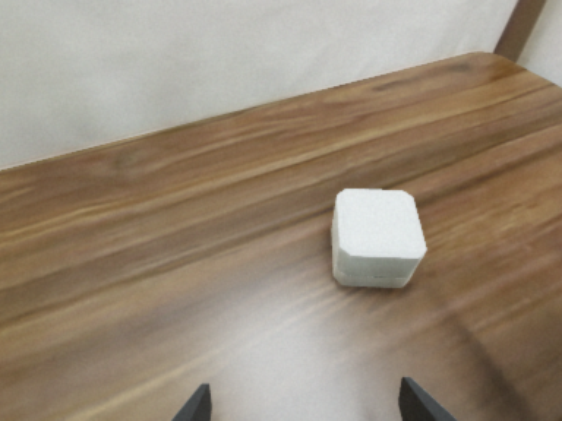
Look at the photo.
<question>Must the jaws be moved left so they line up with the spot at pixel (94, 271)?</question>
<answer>yes</answer>
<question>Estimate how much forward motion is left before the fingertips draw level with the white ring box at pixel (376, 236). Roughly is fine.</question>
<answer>7 cm</answer>
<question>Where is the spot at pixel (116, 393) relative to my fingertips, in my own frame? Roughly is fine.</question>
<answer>left by 10 cm, down by 4 cm, forward by 3 cm</answer>
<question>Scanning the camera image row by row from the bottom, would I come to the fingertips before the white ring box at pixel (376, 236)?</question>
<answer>yes</answer>
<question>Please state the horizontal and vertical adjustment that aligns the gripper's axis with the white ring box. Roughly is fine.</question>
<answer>right by 4 cm, up by 3 cm</answer>
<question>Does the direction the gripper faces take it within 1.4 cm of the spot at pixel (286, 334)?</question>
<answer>no</answer>
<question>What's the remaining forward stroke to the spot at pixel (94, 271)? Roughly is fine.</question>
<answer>10 cm</answer>
